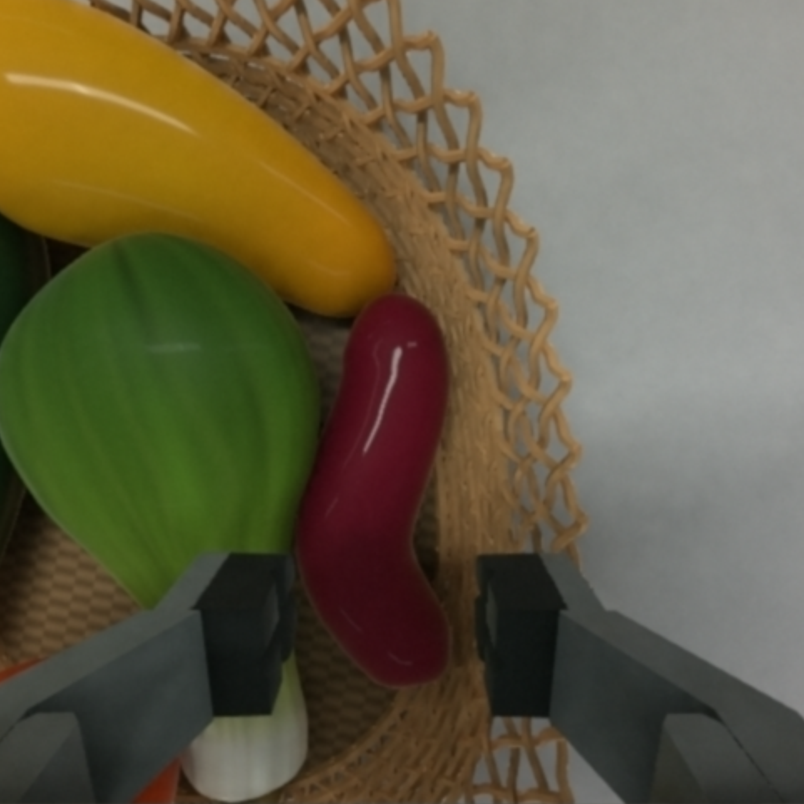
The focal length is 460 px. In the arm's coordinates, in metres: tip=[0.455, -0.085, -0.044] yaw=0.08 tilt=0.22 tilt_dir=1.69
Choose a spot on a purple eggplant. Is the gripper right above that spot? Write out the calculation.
Purple eggplant: at (368, 519)
Going straight down, the gripper lands at: (393, 514)
Error right in the image ≈ -0.007 m
Error up in the image ≈ 0.000 m
Image right, in the arm's axes = (cos(yaw), sin(yaw)) = (cos(0.08), sin(0.08)) = (0.997, 0.080)
Image up, in the arm's axes = (-sin(yaw), cos(yaw)) = (-0.080, 0.997)
Move = error right * image right + error up * image up = -0.007 * (0.997, 0.080) + 0.000 * (-0.080, 0.997) = (-0.007, -0.001) m
New position = tip + move = (0.455, -0.085) + (-0.007, -0.001) = (0.448, -0.086) m
Length of the move = sqrt((-0.007)^2 + (-0.001)^2) = 0.007 m
Lined up (within 0.02 m)? 0.007 < 0.02, so yes
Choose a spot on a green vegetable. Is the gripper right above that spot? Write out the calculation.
Green vegetable: at (203, 368)
Going straight down, the gripper lands at: (393, 514)
Error right in the image ≈ -0.043 m
Error up in the image ≈ 0.040 m
Image right, in the arm's axes = (cos(yaw), sin(yaw)) = (cos(0.08), sin(0.08)) = (0.997, 0.080)
Image up, in the arm's axes = (-sin(yaw), cos(yaw)) = (-0.080, 0.997)
Move = error right * image right + error up * image up = -0.043 * (0.997, 0.080) + 0.040 * (-0.080, 0.997) = (-0.046, 0.036) m
New position = tip + move = (0.455, -0.085) + (-0.046, 0.036) = (0.409, -0.049) m
Length of the move = sqrt((-0.046)^2 + 0.036^2) = 0.058 m
Lined up (within 0.02 m)? 0.058 >= 0.02, so no
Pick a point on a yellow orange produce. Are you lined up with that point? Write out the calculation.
Yellow orange produce: at (142, 144)
Going straight down, the gripper lands at: (393, 514)
Error right in the image ≈ -0.063 m
Error up in the image ≈ 0.096 m
Image right, in the arm's axes = (cos(yaw), sin(yaw)) = (cos(0.08), sin(0.08)) = (0.997, 0.080)
Image up, in the arm's axes = (-sin(yaw), cos(yaw)) = (-0.080, 0.997)
Move = error right * image right + error up * image up = -0.063 * (0.997, 0.080) + 0.096 * (-0.080, 0.997) = (-0.070, 0.091) m
New position = tip + move = (0.455, -0.085) + (-0.070, 0.091) = (0.385, 0.006) m
Length of the move = sqrt((-0.070)^2 + 0.091^2) = 0.115 m
Lined up (within 0.02 m)? 0.115 >= 0.02, so no
